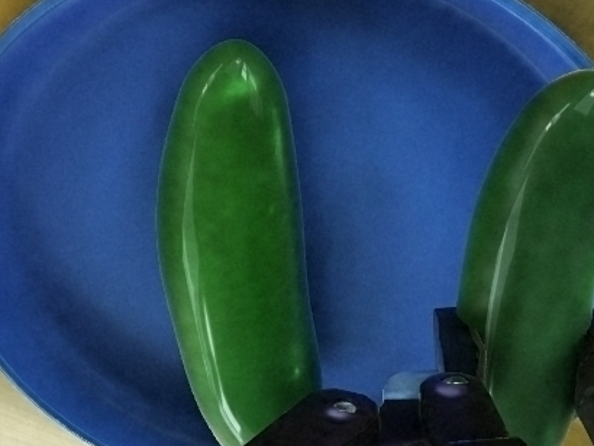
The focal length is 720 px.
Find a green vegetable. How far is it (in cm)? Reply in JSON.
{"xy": [232, 129], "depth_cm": 14.9}
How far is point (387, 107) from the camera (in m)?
0.180
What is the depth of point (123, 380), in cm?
23.5
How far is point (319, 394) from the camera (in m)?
0.120
